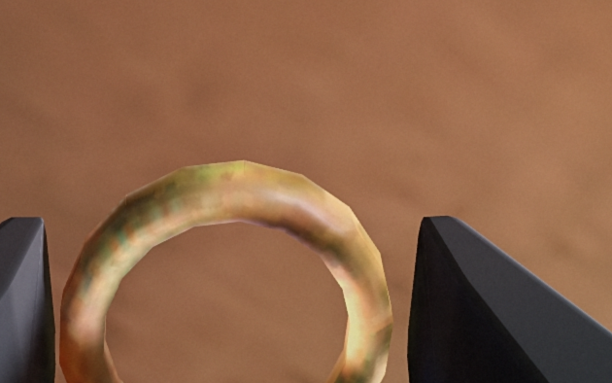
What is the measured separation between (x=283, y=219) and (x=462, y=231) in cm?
1.3

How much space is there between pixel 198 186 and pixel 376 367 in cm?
2.3

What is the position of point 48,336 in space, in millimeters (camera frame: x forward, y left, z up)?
(104, 20, -11)

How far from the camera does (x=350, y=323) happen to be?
10.7 cm

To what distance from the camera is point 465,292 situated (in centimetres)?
8.5

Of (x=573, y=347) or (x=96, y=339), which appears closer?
(x=573, y=347)

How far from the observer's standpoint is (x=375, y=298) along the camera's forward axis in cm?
10.5

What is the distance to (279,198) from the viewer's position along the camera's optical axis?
0.10 m

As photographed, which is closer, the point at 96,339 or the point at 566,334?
the point at 566,334

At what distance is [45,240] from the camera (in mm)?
102

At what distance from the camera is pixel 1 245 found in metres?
0.09

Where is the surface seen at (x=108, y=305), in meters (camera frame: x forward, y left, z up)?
(0.101, 0.015, -0.009)

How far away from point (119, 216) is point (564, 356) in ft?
0.12

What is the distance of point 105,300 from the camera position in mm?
101

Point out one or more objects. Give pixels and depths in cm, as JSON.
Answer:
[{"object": "loose gold ring", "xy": [144, 212], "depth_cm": 9.7}]

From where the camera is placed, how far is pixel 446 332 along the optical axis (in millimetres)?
91
